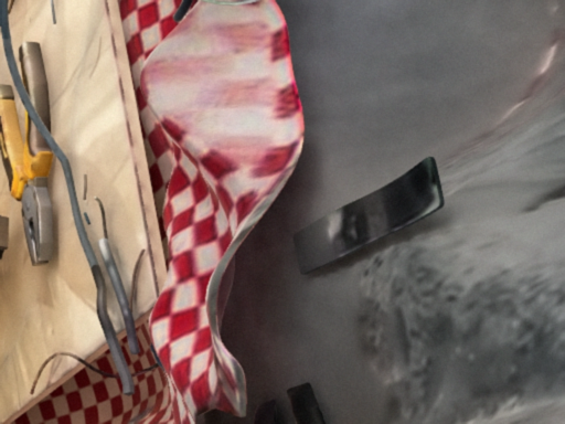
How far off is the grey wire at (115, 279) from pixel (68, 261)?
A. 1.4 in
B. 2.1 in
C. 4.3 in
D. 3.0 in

D.

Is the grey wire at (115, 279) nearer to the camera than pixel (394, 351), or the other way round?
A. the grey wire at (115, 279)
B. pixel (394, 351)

B.

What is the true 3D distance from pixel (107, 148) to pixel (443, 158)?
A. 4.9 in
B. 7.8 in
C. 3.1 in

B.

